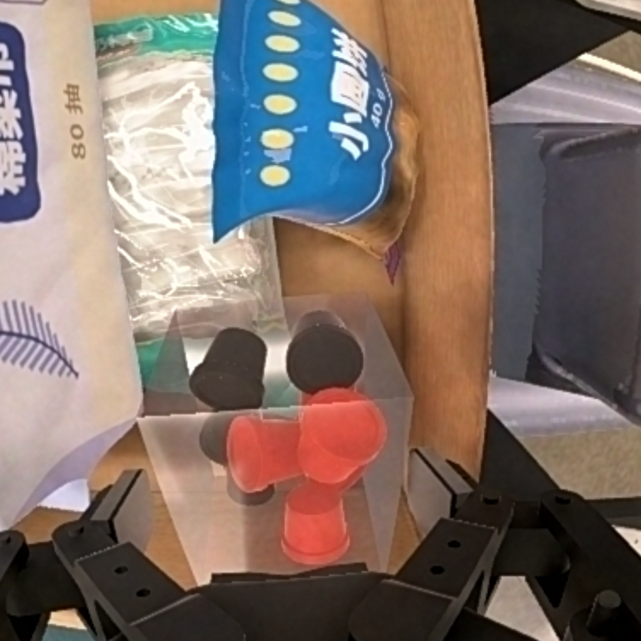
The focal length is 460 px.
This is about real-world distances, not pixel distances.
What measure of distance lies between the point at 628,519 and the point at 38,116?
15.95 inches

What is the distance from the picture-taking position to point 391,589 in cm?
6.1

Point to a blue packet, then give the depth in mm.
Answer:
(357,169), 152 mm

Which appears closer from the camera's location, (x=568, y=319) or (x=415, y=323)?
(x=415, y=323)

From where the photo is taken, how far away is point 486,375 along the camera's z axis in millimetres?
145

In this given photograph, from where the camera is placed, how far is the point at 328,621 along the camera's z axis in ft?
0.211

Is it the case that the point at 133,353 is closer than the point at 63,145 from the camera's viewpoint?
No

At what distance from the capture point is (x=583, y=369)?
1.052ft

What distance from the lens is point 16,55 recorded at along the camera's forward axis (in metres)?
0.114

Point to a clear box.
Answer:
[295, 391]

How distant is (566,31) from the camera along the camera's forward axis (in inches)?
11.04

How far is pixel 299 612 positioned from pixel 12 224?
13.3 centimetres

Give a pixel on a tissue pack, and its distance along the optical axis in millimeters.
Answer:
(17, 369), 120 millimeters

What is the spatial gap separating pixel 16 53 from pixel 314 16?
0.334ft

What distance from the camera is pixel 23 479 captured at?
0.382 feet

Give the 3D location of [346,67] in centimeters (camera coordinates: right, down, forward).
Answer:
(1.1, -8.5, 14.1)

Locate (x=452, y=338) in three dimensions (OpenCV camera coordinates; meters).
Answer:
(0.052, 0.006, 0.176)

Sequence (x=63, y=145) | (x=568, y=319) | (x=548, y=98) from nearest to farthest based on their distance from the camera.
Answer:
(x=63, y=145) < (x=568, y=319) < (x=548, y=98)

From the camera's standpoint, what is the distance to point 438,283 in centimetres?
19.0

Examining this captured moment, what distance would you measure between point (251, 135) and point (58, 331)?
91 millimetres
